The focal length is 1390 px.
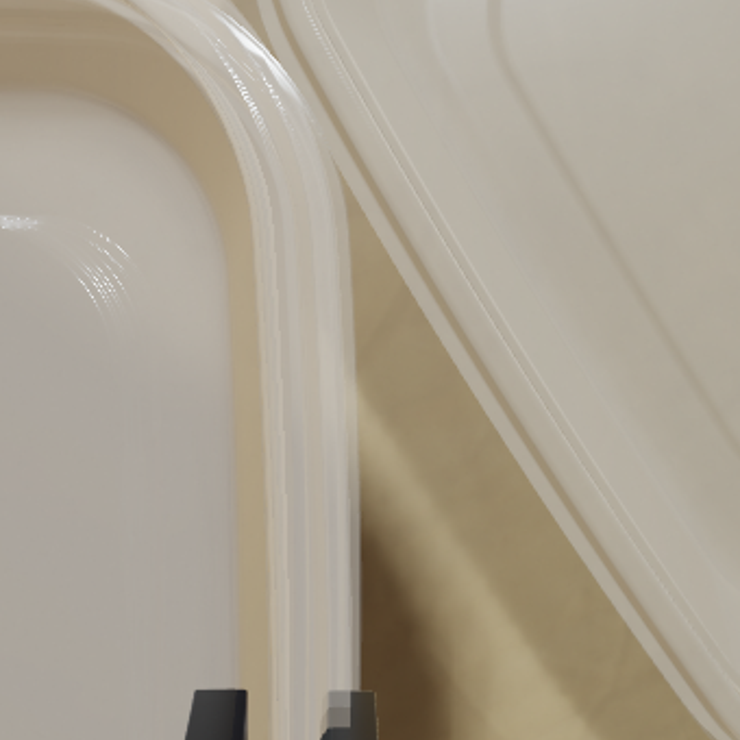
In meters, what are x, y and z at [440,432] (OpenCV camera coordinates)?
(0.014, 0.012, 0.276)

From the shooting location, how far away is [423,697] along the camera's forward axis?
0.925ft

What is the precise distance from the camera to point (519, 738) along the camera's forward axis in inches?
11.17

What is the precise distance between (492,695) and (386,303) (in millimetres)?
83

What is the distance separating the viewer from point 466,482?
277mm

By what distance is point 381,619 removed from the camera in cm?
28.0

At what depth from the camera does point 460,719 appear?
283mm

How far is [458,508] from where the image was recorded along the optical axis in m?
0.278

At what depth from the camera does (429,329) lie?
0.274 m

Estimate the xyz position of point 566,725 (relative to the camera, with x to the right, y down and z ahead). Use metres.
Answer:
(0.040, 0.073, 0.284)

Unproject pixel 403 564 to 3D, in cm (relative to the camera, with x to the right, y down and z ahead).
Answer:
(0.7, 3.9, 27.9)

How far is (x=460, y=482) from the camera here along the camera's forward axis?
277mm

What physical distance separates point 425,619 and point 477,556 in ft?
0.055

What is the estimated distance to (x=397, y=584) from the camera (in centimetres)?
27.9
